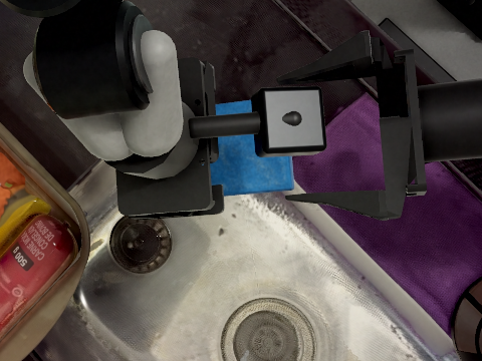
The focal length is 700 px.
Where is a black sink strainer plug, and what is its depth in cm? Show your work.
Position in the image: (147, 236)
Edges: (109, 242), (171, 248)
Size in pixels = √((171 − 109)² + (248 − 242)²) = 62 px
True size ≈ 8.2 cm
Distance = focal length × true size ÷ size in pixels = 700 × 8.2 ÷ 62 = 92.6 cm
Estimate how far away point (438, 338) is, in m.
0.832
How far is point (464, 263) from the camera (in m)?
0.683
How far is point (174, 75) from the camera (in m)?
0.372
